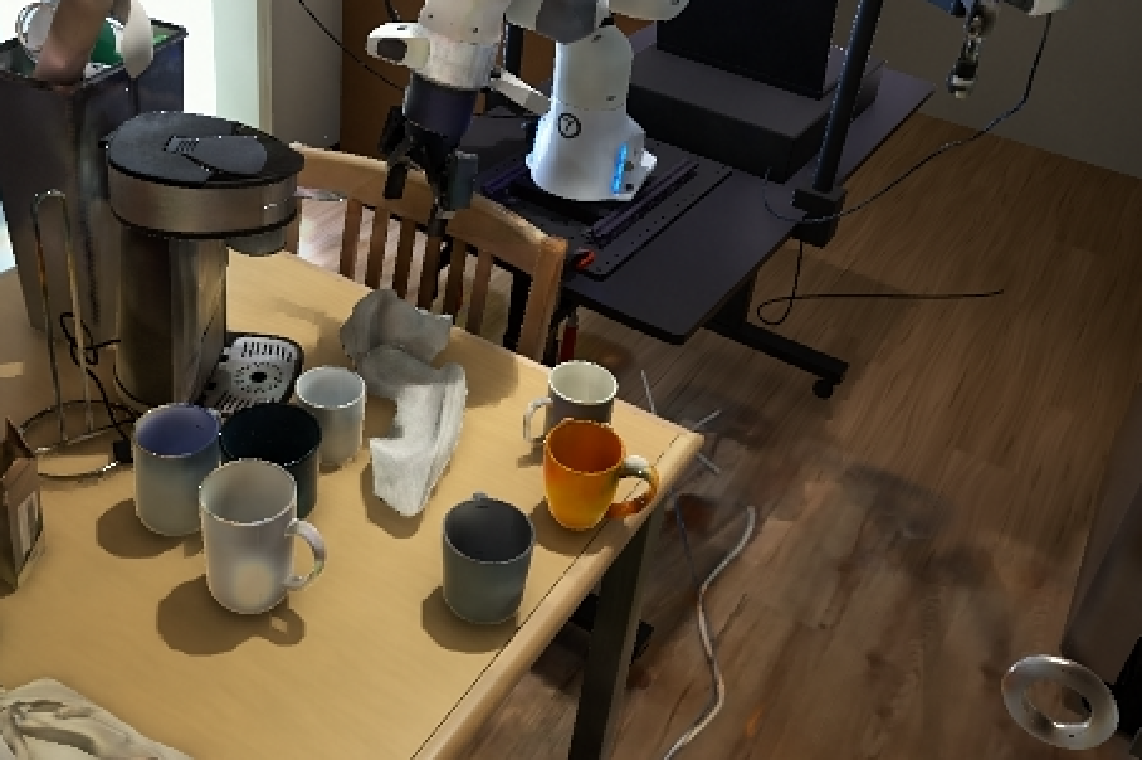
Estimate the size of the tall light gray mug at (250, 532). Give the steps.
Real span: about 14.0 cm
Endpoints: (218, 468), (283, 598)
Span in the image = sqrt((283 - 218)^2 + (598 - 468)^2) = 145 px
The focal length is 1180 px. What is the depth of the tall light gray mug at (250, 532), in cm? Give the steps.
Distance = focal length * real span / span in the image = 1180 * 14.0 / 145 = 113.9 cm
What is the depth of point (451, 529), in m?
1.158
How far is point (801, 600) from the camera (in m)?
2.257
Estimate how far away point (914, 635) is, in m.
2.208
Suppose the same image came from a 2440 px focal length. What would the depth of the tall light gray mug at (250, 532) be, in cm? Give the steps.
Distance = focal length * real span / span in the image = 2440 * 14.0 / 145 = 235.6 cm
